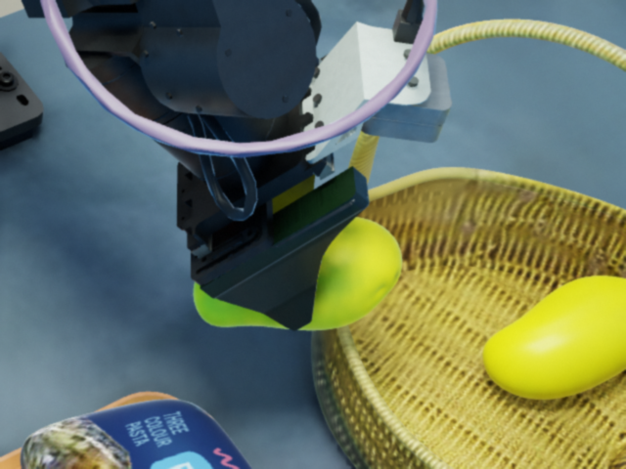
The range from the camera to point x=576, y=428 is 41.2 in.
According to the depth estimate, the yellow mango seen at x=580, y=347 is 40.2 in from the camera.
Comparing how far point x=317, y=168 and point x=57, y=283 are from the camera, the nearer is point x=317, y=168.
